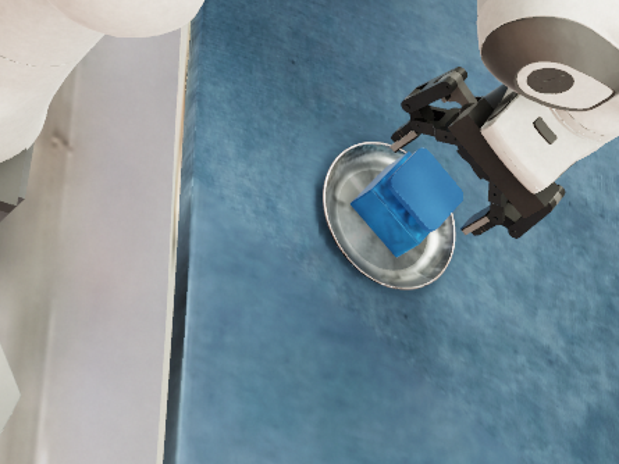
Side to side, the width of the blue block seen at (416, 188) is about 0.3 ft.
